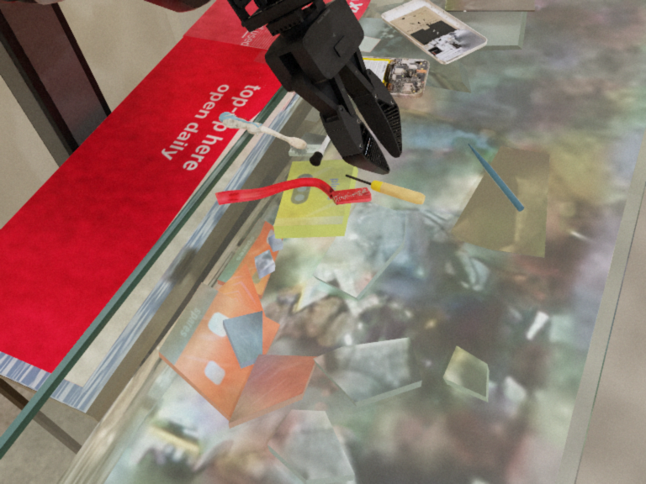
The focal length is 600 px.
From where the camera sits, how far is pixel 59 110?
128.9 centimetres

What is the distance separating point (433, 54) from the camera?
0.822 meters

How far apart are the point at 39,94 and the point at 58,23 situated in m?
0.150

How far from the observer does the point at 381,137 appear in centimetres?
63.9

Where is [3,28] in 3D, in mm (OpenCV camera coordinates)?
(-596, -398, 1125)

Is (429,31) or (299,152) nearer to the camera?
(299,152)

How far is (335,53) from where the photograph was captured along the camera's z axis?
0.550m

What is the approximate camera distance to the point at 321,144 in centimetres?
72.8

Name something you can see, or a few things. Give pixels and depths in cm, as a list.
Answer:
- tan handled screwdriver (404,194): 66.1 cm
- toothbrush (225,118): 78.7 cm
- red wire brush (244,196): 68.7 cm
- phone back cover (442,23): 87.2 cm

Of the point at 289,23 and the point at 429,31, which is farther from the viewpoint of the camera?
the point at 429,31

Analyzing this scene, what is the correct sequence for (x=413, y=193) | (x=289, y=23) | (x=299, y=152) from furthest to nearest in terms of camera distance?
(x=299, y=152) → (x=413, y=193) → (x=289, y=23)

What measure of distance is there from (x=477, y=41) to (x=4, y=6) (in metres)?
0.863

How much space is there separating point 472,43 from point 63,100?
0.893 m

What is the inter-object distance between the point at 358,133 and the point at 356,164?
36 millimetres

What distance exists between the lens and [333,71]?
1.797 feet

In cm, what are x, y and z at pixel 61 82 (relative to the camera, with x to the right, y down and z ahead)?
(-55.3, -33.7, 127.5)

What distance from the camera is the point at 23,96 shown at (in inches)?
49.71

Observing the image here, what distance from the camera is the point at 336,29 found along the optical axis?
1.812 feet
